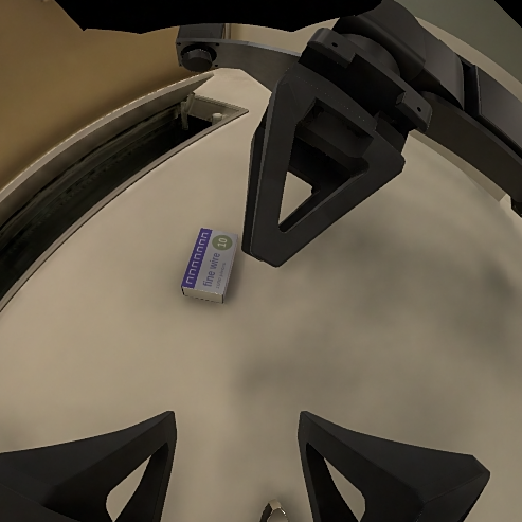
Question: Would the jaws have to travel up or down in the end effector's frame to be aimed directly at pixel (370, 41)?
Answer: up

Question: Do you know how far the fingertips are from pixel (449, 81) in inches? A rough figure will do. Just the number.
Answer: 9

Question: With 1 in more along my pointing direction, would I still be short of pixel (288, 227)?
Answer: Yes.

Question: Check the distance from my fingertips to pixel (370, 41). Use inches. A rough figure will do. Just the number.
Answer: 8

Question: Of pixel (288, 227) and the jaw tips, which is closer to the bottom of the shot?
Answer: The jaw tips.

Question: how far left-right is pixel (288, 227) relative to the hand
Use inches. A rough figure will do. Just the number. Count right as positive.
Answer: 1

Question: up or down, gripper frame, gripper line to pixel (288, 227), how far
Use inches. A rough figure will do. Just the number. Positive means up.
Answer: 3

